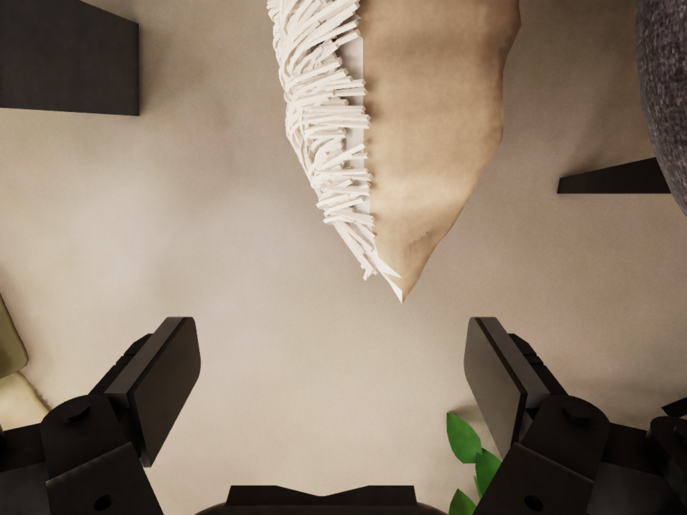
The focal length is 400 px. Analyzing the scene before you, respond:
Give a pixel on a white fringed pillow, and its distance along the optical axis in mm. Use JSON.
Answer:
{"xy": [423, 93], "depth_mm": 216}

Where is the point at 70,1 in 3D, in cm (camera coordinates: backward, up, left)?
(-50.5, 32.6, 34.7)

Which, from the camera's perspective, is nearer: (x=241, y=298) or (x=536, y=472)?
(x=536, y=472)

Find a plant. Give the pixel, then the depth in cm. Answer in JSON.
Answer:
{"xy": [467, 453], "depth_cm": 67.6}

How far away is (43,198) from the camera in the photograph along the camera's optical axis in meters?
0.756

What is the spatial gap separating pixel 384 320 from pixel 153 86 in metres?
0.560

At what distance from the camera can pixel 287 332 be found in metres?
0.756

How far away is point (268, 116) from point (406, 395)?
55.8cm

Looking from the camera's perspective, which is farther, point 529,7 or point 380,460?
point 380,460

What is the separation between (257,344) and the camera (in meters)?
0.776

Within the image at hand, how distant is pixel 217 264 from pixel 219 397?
0.297 m

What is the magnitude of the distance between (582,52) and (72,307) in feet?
3.313

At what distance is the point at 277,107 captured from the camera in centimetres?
63.6

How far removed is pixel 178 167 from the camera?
694 mm

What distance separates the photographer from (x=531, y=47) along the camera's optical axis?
1.824ft

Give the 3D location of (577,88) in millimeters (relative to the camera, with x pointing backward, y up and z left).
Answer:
(-561, 239, -330)

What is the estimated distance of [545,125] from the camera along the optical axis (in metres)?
0.582

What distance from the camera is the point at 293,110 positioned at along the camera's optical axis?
0.304 m

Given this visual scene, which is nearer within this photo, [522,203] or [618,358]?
[522,203]
